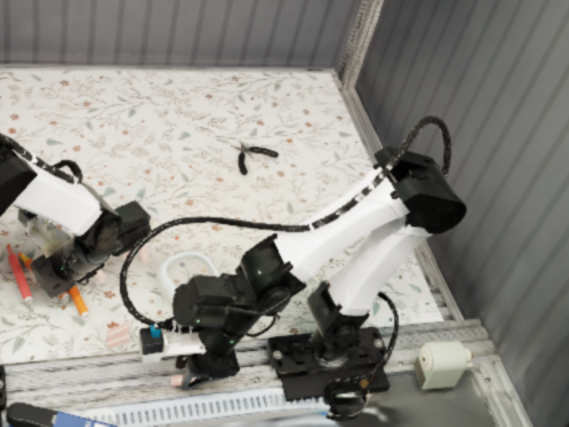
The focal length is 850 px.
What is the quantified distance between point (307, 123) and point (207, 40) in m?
0.291

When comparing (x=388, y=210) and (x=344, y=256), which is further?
(x=344, y=256)

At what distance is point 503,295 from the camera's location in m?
1.461

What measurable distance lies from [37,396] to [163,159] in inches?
22.24

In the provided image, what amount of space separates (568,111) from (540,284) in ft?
0.914

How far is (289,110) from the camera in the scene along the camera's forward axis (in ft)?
6.038

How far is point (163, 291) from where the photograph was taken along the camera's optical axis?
4.605 feet

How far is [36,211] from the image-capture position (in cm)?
105.7

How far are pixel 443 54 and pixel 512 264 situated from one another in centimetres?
43.8

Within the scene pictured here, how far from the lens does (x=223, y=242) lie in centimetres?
153.8

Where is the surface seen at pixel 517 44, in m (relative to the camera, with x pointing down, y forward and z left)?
(-0.275, 1.393, -0.381)

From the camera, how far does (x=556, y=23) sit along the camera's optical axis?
130.0 cm

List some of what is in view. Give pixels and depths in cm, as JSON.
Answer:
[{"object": "red pen", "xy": [28, 298], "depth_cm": 134.4}, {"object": "orange pen", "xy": [73, 294], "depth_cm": 136.9}, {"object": "pale green rounded block", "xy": [447, 368], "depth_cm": 137.8}, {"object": "black pliers", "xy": [243, 168], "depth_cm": 166.3}]

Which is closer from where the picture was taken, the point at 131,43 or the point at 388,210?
the point at 388,210

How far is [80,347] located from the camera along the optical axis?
4.336 feet

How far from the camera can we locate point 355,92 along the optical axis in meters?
2.013

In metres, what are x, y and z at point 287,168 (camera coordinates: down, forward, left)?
(-0.090, 1.710, -0.005)

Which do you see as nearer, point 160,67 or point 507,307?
point 507,307
